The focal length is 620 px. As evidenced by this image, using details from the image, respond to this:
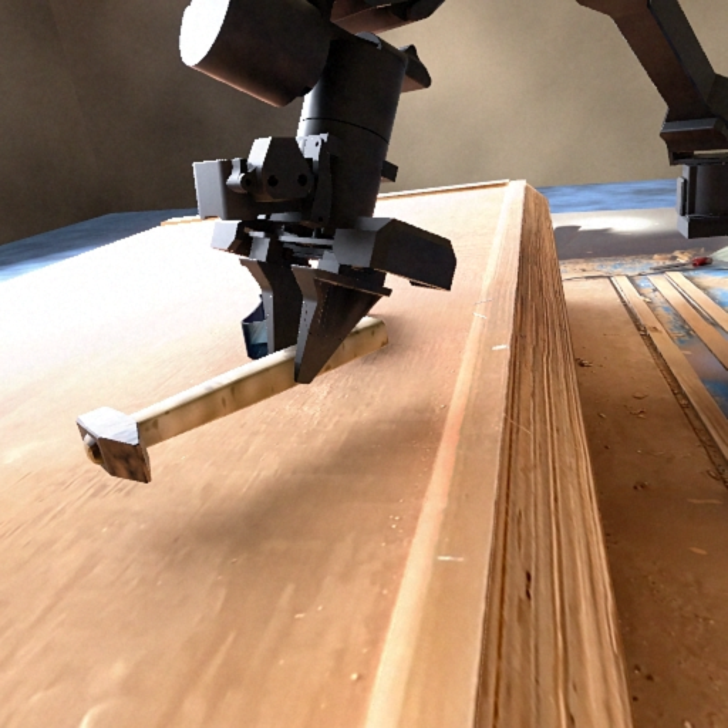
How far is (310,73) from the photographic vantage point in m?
0.335

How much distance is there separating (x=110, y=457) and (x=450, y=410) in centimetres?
19.9

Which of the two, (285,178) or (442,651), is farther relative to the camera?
(285,178)

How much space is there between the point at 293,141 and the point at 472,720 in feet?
0.873

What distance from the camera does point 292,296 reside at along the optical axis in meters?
0.408

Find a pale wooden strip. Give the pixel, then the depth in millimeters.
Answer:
(397, 195), 1402 millimeters

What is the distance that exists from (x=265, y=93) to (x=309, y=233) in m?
0.095

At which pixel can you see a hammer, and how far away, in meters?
(142,428), 0.331 meters

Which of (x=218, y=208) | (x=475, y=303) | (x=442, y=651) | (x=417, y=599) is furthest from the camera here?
(x=475, y=303)

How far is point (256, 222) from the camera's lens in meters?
0.420

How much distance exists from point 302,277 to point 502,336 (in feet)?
0.671

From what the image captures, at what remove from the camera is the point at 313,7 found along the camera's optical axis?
13.22 inches

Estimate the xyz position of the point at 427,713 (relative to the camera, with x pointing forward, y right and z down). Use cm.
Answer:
(19.7, 2.0, 11.1)

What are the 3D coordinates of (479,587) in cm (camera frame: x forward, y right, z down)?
(24.4, 4.6, 8.9)

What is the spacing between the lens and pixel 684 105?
638mm

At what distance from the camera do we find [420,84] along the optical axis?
396mm

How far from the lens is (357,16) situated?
0.376 m

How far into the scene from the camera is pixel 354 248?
12.45 inches

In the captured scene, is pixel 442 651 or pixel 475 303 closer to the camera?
pixel 442 651
